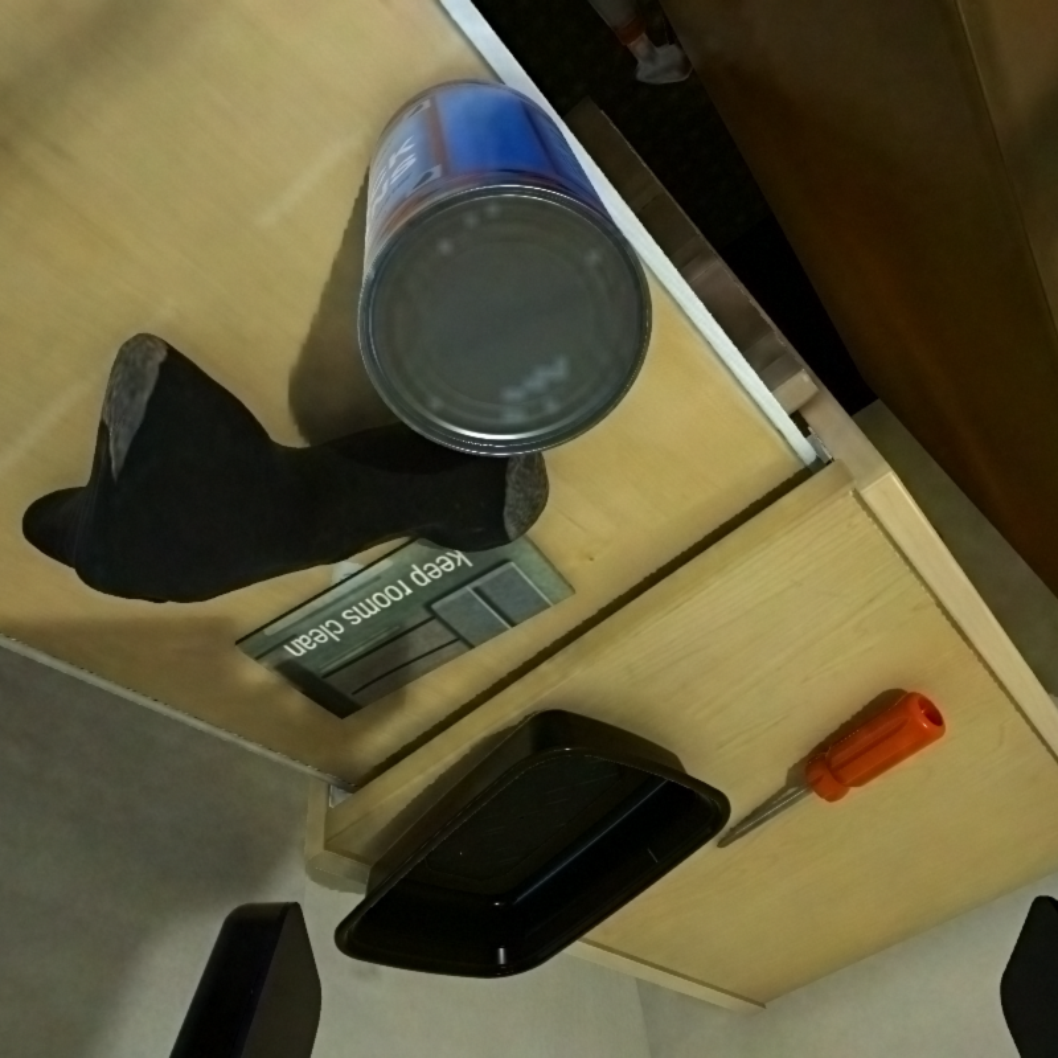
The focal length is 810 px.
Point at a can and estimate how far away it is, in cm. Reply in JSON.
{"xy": [524, 286], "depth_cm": 20.5}
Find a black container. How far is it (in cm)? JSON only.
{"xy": [507, 898], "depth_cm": 54.6}
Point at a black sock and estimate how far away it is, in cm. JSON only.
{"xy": [156, 488], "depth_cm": 27.5}
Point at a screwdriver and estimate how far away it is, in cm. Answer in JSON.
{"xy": [851, 758], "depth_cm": 48.1}
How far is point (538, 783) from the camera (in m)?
0.468
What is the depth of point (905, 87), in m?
0.360
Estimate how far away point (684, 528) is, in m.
0.417
